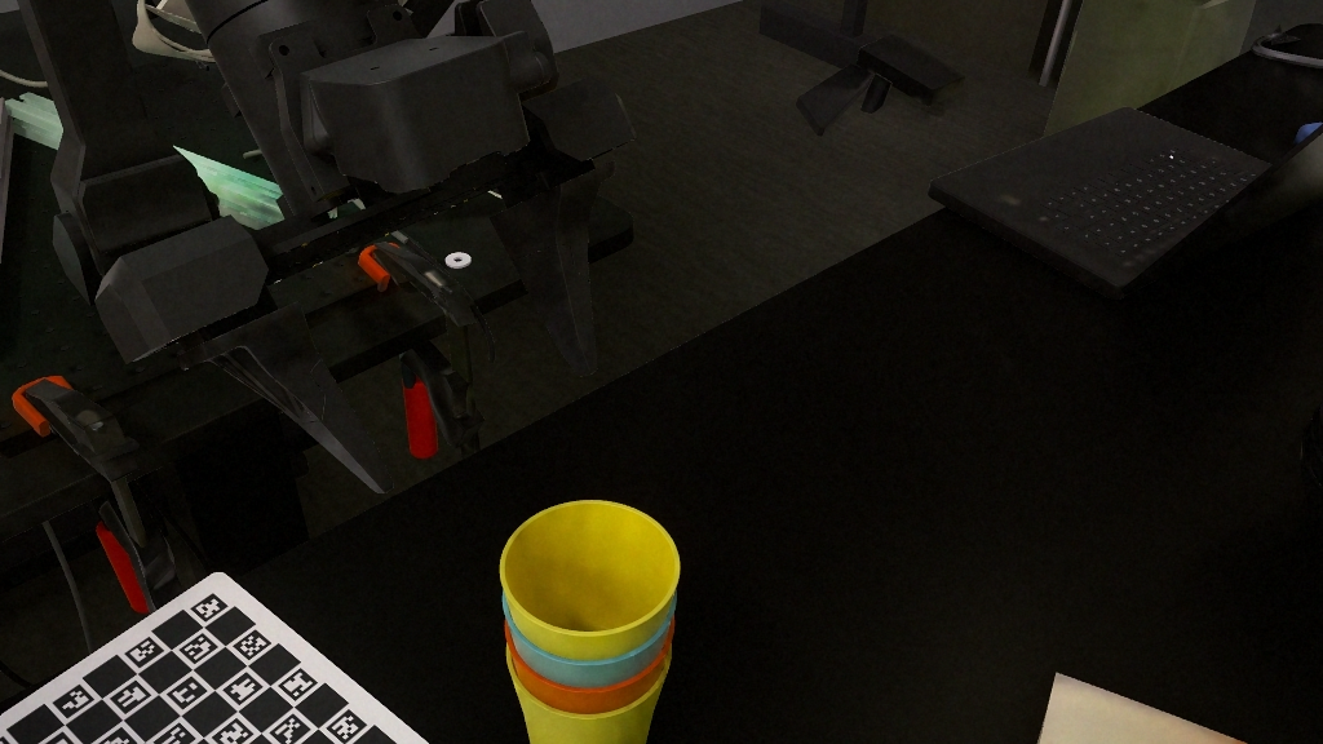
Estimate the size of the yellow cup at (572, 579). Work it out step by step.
Physical size ~ 7.8 cm
Edges: (500, 579), (678, 579)
Size in the image = 678 - 500 = 178 px
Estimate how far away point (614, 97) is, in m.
0.386
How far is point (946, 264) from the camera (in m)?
0.939
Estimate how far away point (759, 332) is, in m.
0.845
